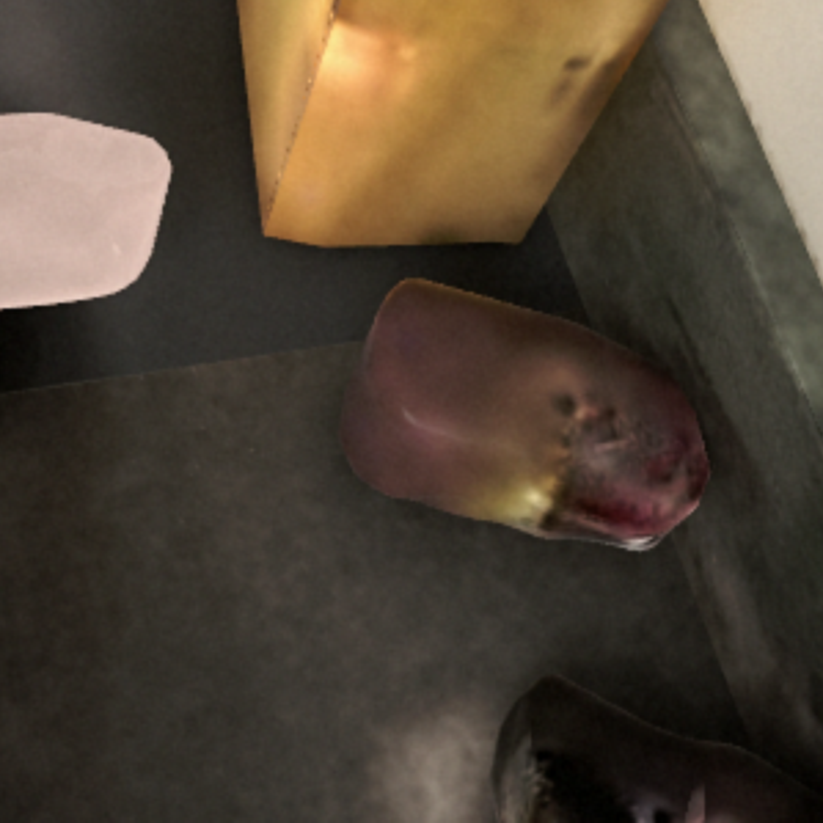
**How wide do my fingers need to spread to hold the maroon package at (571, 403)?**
63 mm.

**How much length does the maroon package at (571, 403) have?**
107 mm.

